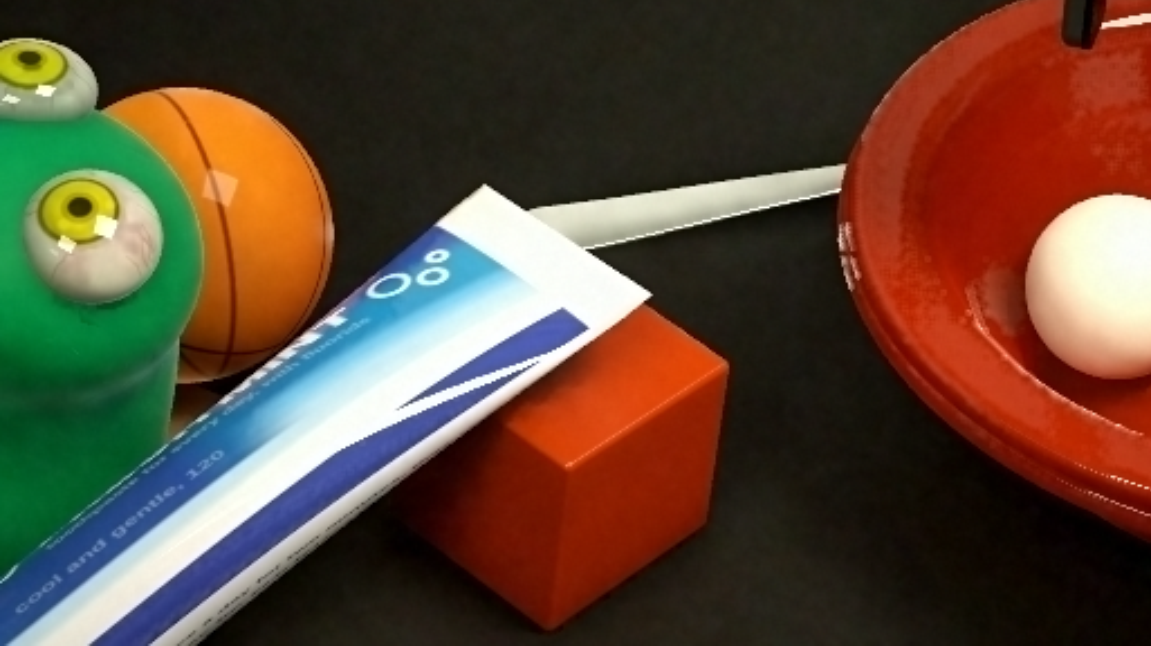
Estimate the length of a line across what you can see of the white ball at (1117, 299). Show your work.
Physical size ≈ 3.9 cm
Edge pixels: (1117, 195), (1117, 379)
Size in the image = 379 − 195 = 184 px
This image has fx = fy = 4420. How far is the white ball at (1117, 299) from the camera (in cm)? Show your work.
Depth = focal length × physical size / size in the image = 4420 × 3.9 / 184 = 93.7 cm
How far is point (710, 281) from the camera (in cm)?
98.2
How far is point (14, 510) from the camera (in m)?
0.853
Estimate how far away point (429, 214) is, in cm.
99.0
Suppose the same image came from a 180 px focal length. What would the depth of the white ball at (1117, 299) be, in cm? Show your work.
Depth = focal length × physical size / size in the image = 180 × 3.9 / 184 = 3.8 cm
